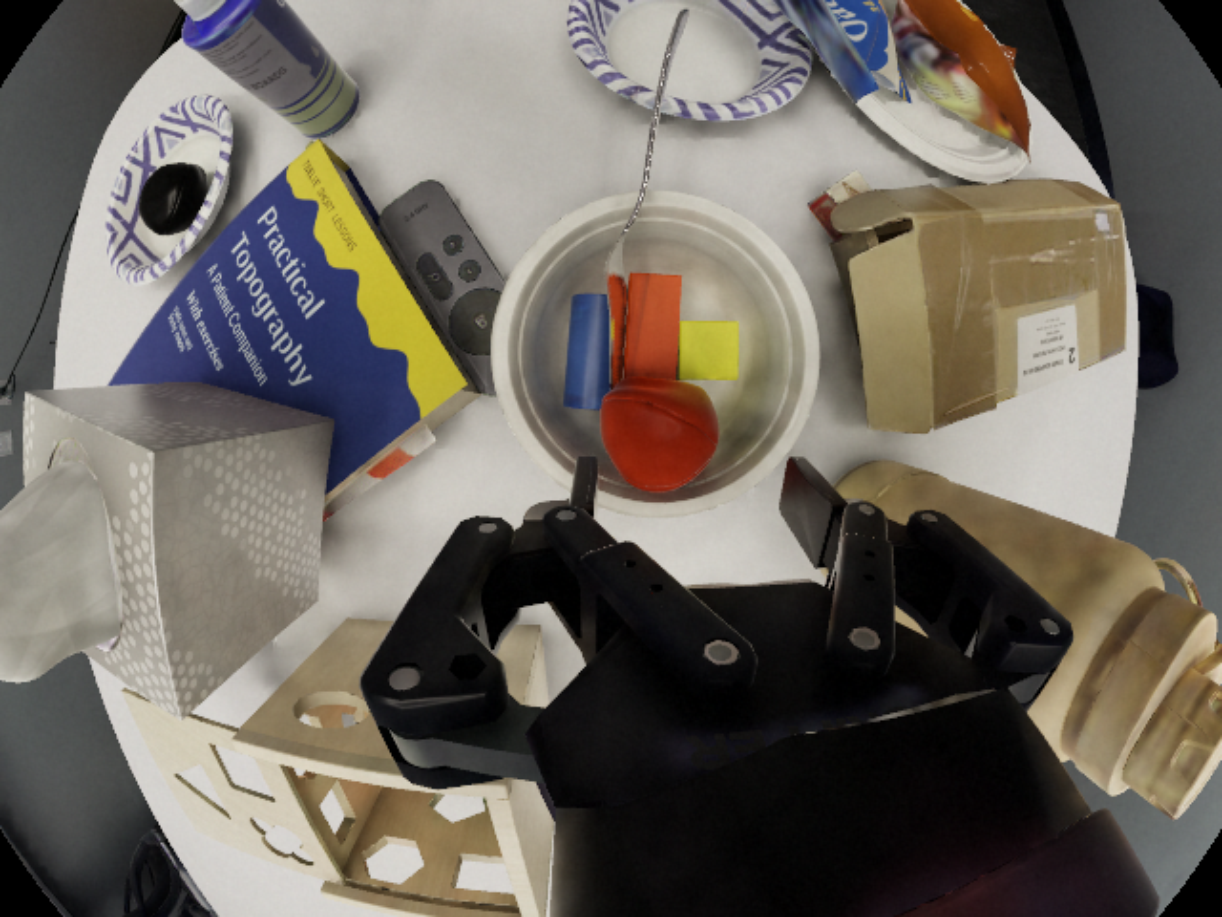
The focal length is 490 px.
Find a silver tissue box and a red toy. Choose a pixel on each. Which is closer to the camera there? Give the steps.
Silver tissue box: at (184, 539), depth ≈ 12.6 cm
Red toy: at (640, 446), depth ≈ 21.1 cm
Compare the depths: 12.6 < 21.1
Closer to the camera: silver tissue box
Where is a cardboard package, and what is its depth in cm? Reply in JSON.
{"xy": [995, 314], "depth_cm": 21.5}
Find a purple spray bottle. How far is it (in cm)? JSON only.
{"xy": [296, 83], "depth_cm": 17.9}
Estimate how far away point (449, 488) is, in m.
0.29
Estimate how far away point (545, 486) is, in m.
0.29
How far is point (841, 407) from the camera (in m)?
0.29
